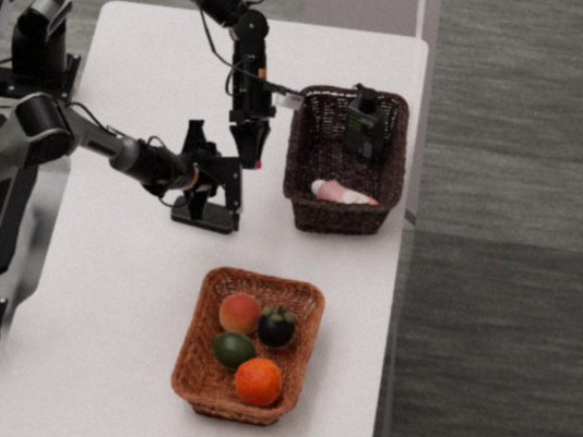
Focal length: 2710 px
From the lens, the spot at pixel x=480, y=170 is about 5.8 m away.
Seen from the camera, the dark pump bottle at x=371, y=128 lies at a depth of 4.7 m.
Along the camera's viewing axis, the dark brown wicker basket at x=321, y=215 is 4.6 m out.
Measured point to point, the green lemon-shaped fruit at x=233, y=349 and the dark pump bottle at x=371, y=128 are 0.6 m apart.
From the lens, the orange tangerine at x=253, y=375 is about 4.3 m away.
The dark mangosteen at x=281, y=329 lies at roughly 4.3 m from the camera.
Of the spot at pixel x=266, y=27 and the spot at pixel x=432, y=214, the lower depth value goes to the spot at pixel x=266, y=27.
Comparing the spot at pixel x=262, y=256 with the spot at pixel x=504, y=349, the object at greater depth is the spot at pixel x=504, y=349.
